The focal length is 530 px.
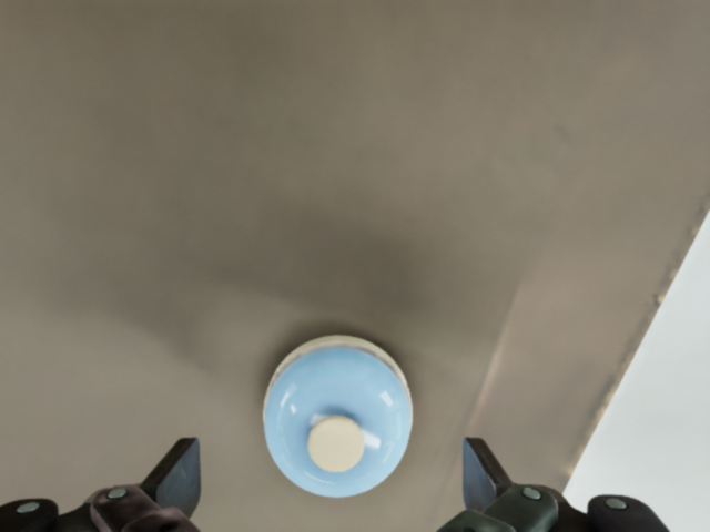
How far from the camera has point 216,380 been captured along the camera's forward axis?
23.8 centimetres

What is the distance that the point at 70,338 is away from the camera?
0.236 m

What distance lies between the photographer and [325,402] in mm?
201

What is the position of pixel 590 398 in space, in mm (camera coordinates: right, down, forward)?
(107, 60, 240)

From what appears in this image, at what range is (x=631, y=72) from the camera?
23.0 centimetres

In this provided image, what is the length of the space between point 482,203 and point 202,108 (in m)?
0.128

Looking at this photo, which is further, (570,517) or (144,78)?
(144,78)

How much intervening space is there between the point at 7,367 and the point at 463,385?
204 mm

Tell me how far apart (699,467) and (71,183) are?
310 millimetres

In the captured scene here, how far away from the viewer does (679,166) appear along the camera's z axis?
0.233m

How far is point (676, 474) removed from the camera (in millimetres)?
245

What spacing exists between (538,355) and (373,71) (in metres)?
0.145

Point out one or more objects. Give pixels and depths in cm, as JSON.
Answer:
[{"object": "light blue bell", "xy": [353, 382], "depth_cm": 20.3}]

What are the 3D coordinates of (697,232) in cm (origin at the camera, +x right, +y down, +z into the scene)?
(15.1, -1.5, 23.5)

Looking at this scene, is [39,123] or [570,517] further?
[39,123]

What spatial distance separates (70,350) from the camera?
0.775ft

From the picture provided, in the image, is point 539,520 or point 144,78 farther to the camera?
point 144,78

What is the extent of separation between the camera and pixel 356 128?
23.0 cm
